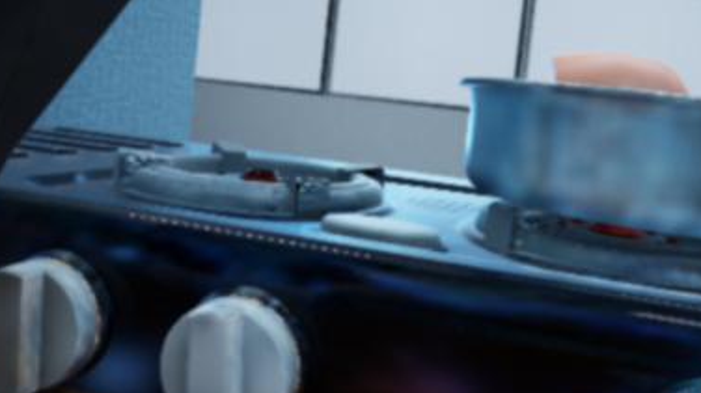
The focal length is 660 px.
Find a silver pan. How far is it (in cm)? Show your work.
Pixel: (673, 148)
Opposite edges: (639, 228), (656, 91)
Apparent span = √((656 - 639)² + (228 - 91)²) = 138 px
Physical span ≈ 3.0 cm
Distance from the camera = focal length · physical span / apparent span = 660 · 3.0 / 138 = 14.3 cm
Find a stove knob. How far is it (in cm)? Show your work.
Pixel: (43, 308)
Opposite edges: (22, 262), (46, 388)
Apparent span = √((46 - 22)² + (388 - 262)²) = 128 px
Physical span ≈ 2.8 cm
Distance from the camera = focal length · physical span / apparent span = 660 · 2.8 / 128 = 14.4 cm
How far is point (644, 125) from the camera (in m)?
0.14
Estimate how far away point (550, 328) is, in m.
0.12
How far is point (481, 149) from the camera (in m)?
0.17
